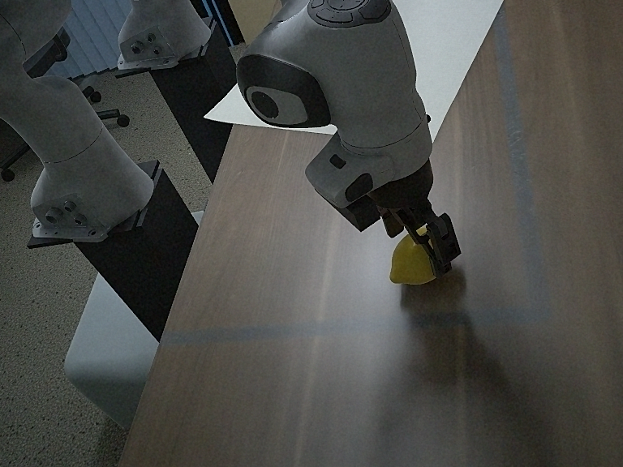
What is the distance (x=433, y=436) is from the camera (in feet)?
2.12

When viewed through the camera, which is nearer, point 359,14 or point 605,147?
point 359,14

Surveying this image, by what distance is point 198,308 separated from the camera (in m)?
0.86

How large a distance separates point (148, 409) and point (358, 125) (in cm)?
44.2

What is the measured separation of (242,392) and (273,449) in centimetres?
8.8

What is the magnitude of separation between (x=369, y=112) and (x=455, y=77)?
0.52 m

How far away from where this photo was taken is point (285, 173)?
100.4 centimetres

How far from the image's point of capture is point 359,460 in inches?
25.74

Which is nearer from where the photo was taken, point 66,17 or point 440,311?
point 440,311

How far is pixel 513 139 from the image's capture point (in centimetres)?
90.3

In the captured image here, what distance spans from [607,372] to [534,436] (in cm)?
10.2

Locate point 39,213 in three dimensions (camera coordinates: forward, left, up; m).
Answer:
(1.056, 0.454, 0.033)

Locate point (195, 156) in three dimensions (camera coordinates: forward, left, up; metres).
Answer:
(2.636, 0.485, 0.319)

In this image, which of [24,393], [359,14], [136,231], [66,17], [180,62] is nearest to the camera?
[359,14]

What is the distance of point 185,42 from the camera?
135.7cm

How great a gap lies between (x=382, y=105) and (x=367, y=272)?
302mm

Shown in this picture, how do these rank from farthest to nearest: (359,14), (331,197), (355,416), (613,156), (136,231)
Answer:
(136,231) > (613,156) > (355,416) > (331,197) > (359,14)

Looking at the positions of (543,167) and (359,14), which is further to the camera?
(543,167)

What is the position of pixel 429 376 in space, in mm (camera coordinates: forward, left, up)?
(694, -129, -157)

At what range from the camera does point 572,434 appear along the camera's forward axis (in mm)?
609

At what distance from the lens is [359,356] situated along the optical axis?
2.420ft

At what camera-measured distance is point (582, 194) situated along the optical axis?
0.80 m

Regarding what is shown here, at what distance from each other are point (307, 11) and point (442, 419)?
42.4cm
